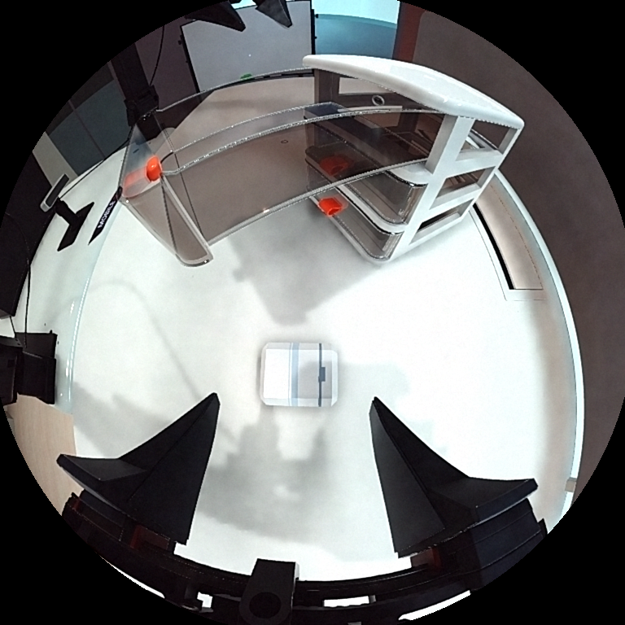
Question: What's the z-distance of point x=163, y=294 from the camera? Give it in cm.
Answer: 19.3cm

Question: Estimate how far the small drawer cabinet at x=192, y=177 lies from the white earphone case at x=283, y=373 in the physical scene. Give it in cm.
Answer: 12.7cm

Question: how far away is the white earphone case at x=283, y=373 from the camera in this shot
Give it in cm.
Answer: 14.7cm

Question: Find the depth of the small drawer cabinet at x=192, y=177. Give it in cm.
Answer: 5.0cm

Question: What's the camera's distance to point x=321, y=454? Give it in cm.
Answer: 14.7cm

